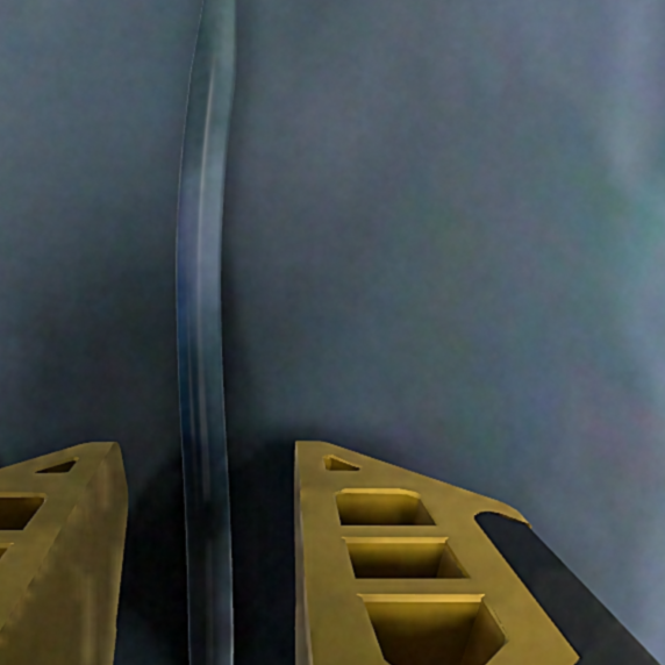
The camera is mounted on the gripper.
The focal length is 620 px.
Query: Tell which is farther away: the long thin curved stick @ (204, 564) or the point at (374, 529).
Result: The long thin curved stick @ (204, 564) lies farther out.
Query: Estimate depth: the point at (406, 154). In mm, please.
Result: 113 mm or so.
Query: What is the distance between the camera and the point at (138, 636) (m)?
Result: It's 0.103 m away.
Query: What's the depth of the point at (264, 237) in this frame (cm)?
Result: I'd estimate 10.8 cm.
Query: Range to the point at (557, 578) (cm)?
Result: Around 5.9 cm.
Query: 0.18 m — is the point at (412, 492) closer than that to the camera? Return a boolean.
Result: True
